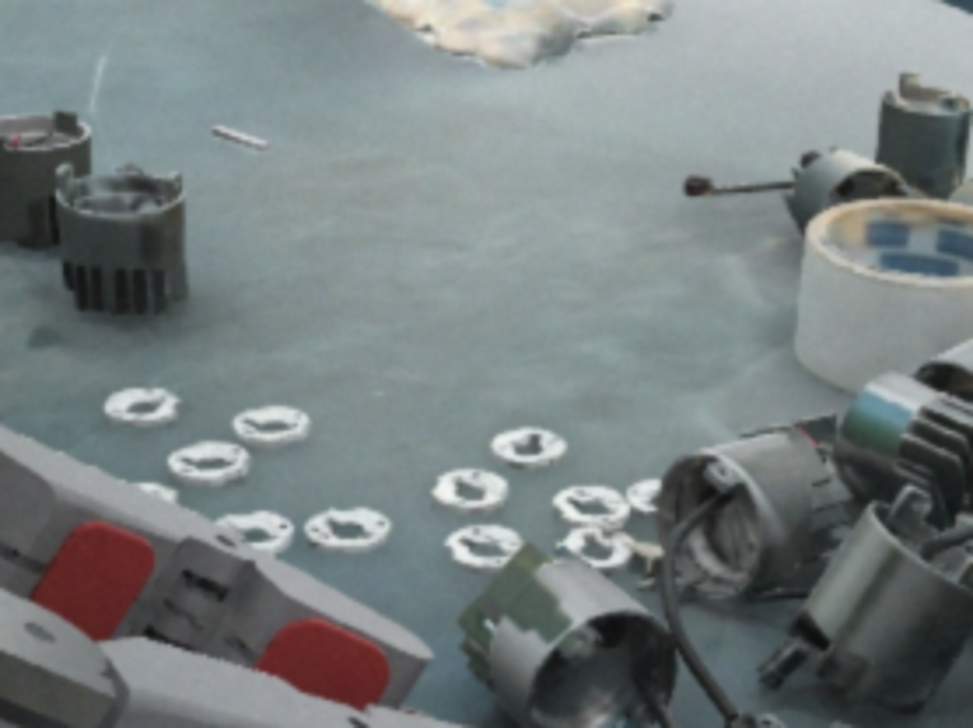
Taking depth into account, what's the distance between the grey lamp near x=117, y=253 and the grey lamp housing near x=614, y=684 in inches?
The grey lamp near x=117, y=253 and the grey lamp housing near x=614, y=684 are 12.1 inches apart.
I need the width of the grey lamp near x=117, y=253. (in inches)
The real-world width of the grey lamp near x=117, y=253 is close to 1.7 inches.
